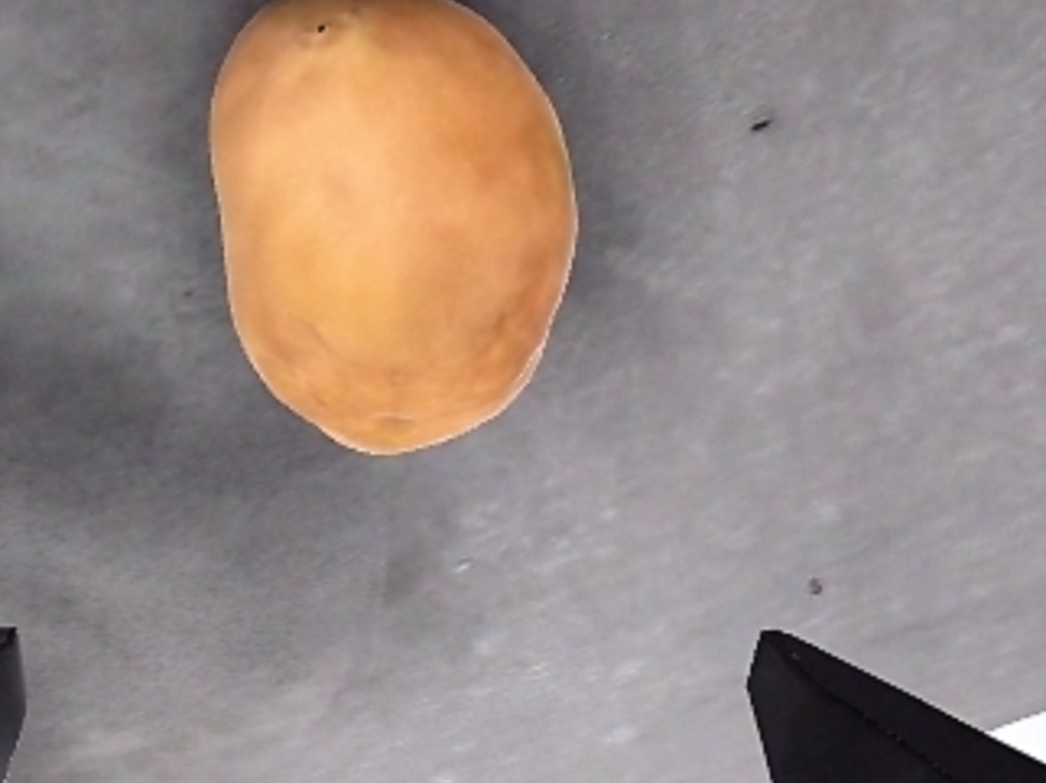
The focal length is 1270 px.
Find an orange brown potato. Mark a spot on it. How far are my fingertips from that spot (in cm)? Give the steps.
Where the fingertips would meet: pixel (389, 644), depth ~ 15.2 cm
Orange brown potato: pixel (326, 95), depth ~ 18.7 cm
Ahead = object depth - fingertip depth = 18.7 - 15.2 = 3.5 cm
Right of the fingertips ~ -0.8 cm
Down from the fingertips ~ -7.8 cm
Distance = sqrt(ahead**2 + right**2 + down**2) = sqrt(3.5**2 + (-0.8)**2 + (-7.8)**2) = 8.6 cm
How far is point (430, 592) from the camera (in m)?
0.40
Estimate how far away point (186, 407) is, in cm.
29.8
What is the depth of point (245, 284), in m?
0.21
